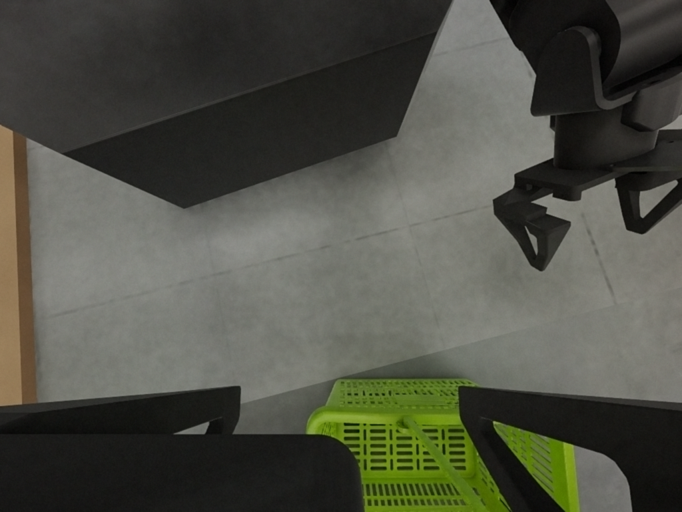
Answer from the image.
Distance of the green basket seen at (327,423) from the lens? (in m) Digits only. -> 0.366
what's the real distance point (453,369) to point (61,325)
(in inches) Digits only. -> 33.5
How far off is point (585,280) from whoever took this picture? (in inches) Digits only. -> 19.3
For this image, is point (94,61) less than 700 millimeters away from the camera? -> yes
